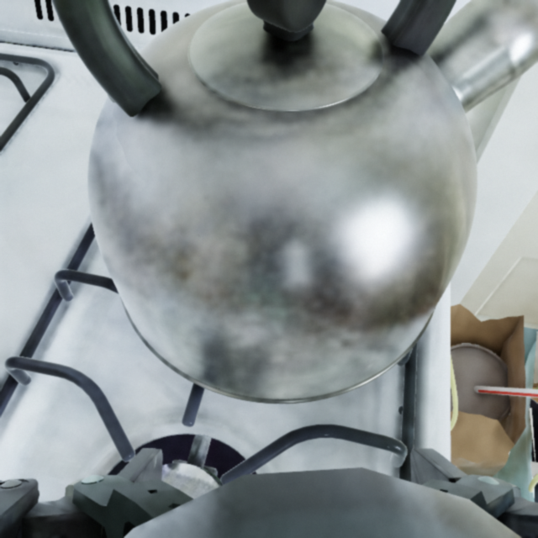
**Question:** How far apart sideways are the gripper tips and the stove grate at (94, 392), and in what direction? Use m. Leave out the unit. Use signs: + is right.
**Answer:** -0.09

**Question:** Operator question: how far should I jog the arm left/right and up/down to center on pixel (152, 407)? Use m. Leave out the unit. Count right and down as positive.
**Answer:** (-0.08, 0.00)

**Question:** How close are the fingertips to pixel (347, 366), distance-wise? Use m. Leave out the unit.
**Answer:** 0.05

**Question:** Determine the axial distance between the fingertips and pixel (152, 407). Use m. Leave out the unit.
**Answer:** 0.11

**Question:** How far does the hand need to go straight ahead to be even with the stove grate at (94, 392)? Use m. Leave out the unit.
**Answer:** 0.06

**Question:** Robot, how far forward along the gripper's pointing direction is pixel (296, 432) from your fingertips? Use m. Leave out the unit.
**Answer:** 0.05

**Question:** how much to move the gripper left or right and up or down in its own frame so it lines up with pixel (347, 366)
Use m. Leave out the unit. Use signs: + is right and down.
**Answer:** (0.03, -0.03)

